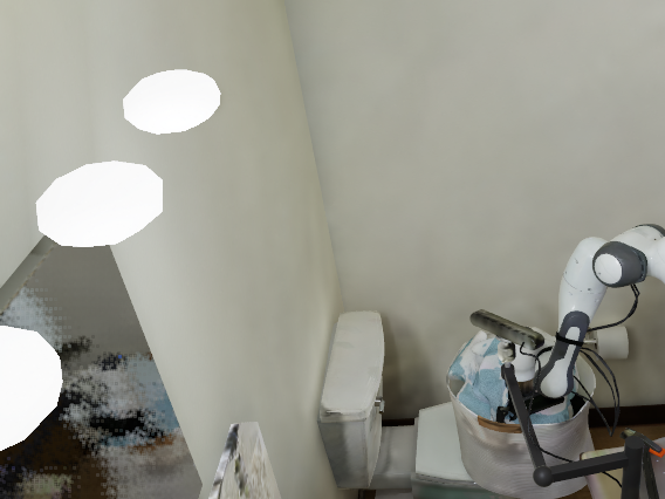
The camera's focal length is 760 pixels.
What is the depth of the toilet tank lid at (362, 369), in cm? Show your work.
True size ~ 17.0 cm
Edges: (329, 362), (381, 373)
Size in pixels = sqrt((381 - 329)**2 + (373 - 362)**2) = 53 px
Depth = focal length * true size / size in pixels = 760 * 17.0 / 53 = 243.8 cm
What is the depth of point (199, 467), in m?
1.271
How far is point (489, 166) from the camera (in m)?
2.440
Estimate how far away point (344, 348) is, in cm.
238.7
